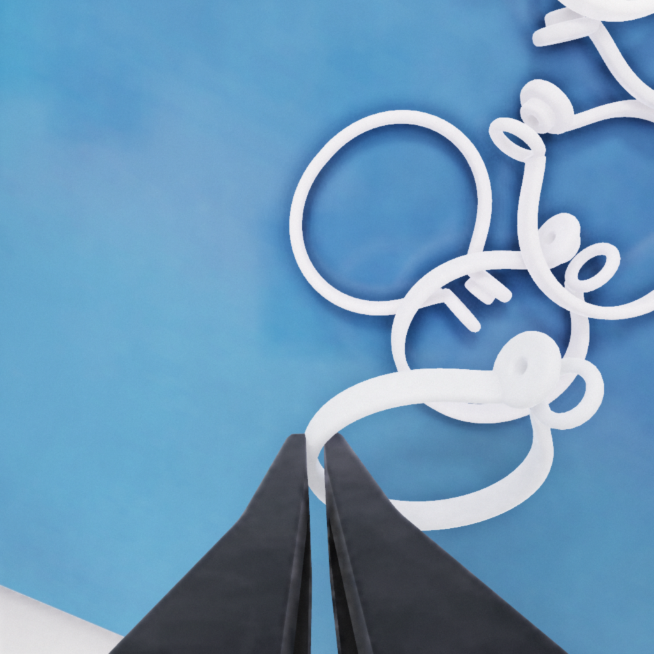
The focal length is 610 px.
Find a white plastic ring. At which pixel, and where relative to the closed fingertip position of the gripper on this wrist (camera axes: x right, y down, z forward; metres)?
(538, 370), offset (0.034, -0.018, -0.021)

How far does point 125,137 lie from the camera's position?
0.14 meters

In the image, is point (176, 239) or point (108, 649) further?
point (108, 649)

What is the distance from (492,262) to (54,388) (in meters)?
0.12

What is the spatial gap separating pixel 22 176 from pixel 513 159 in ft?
0.38

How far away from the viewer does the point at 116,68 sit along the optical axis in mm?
138

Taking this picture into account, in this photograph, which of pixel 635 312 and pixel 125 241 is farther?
pixel 125 241

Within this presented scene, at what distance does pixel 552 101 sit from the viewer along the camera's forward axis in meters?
0.12

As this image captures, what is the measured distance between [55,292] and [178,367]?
36 mm

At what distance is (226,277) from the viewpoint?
0.502 feet

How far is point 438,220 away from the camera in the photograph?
0.14m

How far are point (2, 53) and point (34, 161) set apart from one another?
0.02m

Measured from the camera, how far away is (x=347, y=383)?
161 millimetres

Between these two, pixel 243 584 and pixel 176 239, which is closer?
pixel 243 584

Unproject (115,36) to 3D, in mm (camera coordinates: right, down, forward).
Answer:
(-46, -64, 135)

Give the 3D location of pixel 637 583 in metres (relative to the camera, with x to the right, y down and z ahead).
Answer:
(0.089, 0.073, 0.176)

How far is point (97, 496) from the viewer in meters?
0.18

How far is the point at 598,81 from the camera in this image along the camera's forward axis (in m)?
0.13
